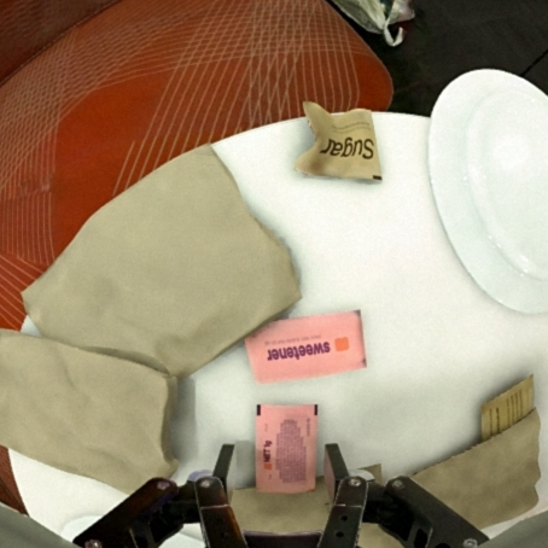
[INFO] the surface at (281, 146) offset from gripper (L/R) (cm; count right as positive): +0.1
[INFO] the surface at (312, 137) horizontal side vs hand: right
[INFO] fingers-to-surface at (281, 146) vertical offset, gripper frame (cm; use signs: + is down): -17.9
